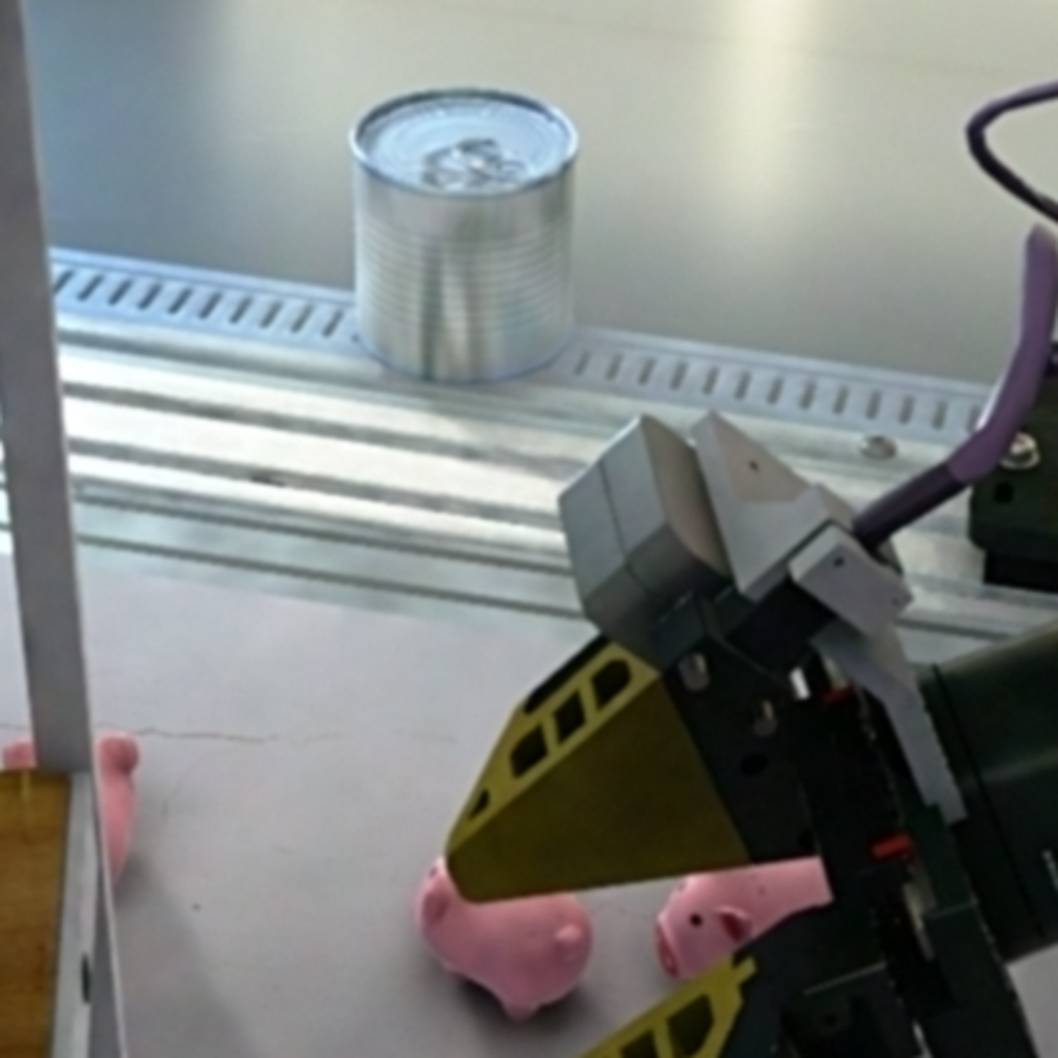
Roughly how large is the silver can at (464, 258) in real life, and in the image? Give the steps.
Real size ≈ 10.5 cm
Endpoints: (464, 87), (464, 385)
Apparent size = 385 − 87 = 298 px
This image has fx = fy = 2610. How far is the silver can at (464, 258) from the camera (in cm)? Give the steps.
Distance = focal length × real size ÷ apparent size = 2610 × 10.5 ÷ 298 = 92.0 cm
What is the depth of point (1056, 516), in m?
0.780
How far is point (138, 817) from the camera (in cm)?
68.5
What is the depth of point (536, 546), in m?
0.800
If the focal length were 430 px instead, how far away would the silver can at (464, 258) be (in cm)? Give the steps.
Distance = focal length × real size ÷ apparent size = 430 × 10.5 ÷ 298 = 15.2 cm
